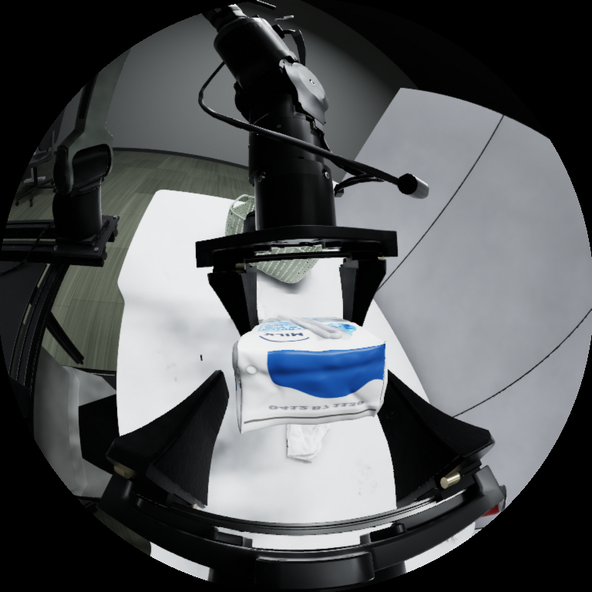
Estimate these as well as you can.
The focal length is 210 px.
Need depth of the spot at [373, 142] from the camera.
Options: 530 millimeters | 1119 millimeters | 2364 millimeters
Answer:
530 millimeters
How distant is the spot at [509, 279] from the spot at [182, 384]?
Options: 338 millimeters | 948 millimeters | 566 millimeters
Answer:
566 millimeters
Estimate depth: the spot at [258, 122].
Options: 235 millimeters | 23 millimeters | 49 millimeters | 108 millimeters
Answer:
108 millimeters
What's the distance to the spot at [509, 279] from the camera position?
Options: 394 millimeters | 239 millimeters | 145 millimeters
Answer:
239 millimeters
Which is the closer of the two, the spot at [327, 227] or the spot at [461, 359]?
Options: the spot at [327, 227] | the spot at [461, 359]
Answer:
the spot at [327, 227]
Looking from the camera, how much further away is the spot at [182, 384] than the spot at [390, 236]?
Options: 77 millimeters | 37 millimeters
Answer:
77 millimeters
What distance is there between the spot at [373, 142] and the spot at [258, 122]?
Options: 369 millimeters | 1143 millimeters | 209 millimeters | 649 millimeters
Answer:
649 millimeters
